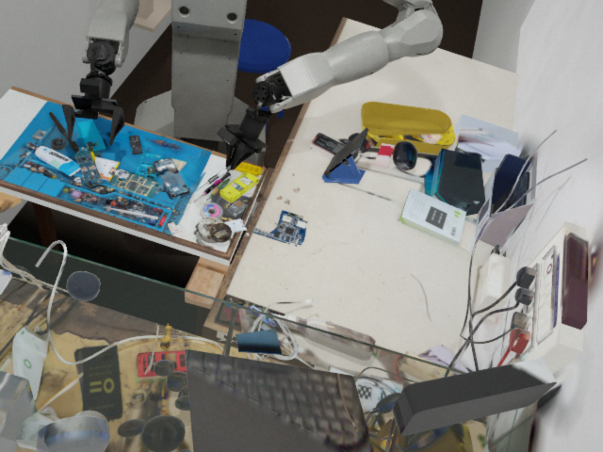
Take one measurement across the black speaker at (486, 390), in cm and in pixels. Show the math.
Actual size: about 27.3 cm
Opposite edges: (393, 413), (552, 375)
Size in the image = sqrt((552 - 393)^2 + (413 - 375)^2) = 163 px
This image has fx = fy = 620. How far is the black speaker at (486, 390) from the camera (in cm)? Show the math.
Depth = focal length * actual size / size in the image = 620 * 27.3 / 163 = 103.8 cm
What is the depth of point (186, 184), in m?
1.610
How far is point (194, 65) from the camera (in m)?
1.750
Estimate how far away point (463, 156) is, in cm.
178.5
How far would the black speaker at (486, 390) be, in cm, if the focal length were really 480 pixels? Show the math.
Depth = focal length * actual size / size in the image = 480 * 27.3 / 163 = 80.4 cm
